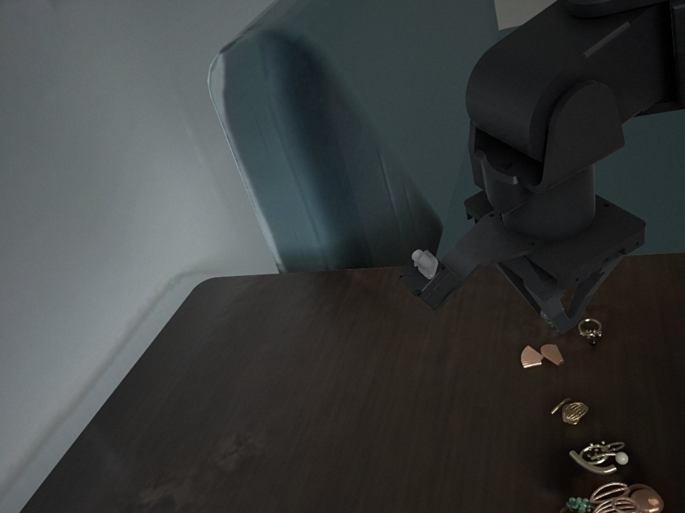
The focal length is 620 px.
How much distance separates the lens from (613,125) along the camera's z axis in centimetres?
32.8

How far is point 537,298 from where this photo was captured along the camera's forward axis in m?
0.397

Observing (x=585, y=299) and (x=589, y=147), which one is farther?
(x=585, y=299)

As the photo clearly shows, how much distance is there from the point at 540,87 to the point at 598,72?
3.4 cm

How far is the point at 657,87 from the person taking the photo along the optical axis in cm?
34.1

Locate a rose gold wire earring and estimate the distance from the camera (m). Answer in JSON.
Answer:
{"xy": [597, 508], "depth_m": 0.376}

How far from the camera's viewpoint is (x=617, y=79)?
1.066 ft

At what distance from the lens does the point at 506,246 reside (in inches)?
14.88

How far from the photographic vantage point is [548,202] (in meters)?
0.357

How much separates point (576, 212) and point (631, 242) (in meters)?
0.037

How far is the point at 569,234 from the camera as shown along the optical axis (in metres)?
0.372

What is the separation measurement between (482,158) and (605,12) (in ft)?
0.333

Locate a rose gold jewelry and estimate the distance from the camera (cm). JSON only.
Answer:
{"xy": [652, 505], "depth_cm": 36.1}

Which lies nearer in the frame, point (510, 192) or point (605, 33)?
point (605, 33)

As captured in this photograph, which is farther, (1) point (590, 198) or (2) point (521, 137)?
(1) point (590, 198)

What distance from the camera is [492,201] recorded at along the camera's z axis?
1.239 ft

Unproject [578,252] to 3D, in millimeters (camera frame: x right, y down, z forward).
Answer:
(139, -3, 362)

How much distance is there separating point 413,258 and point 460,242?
0.046 meters

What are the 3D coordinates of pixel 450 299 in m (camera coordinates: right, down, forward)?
(0.067, 0.027, 0.384)
